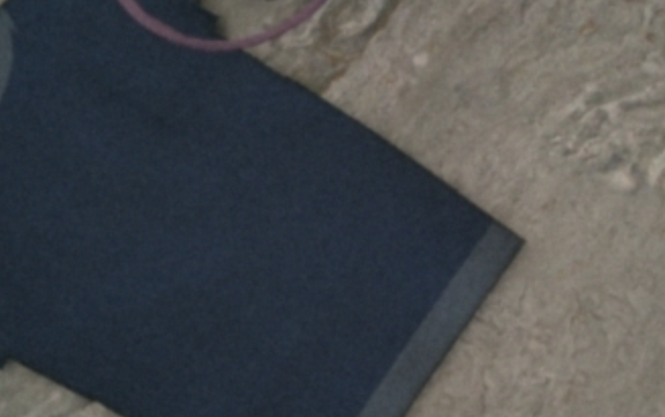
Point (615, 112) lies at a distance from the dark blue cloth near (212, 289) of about 0.32 meters.
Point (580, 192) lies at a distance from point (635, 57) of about 0.11 meters.
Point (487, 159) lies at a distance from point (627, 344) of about 0.17 meters.
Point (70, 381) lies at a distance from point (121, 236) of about 0.11 meters.
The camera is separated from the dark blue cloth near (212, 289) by 2.36 meters.
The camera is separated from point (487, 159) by 2.39 meters.
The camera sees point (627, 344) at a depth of 2.38 meters.
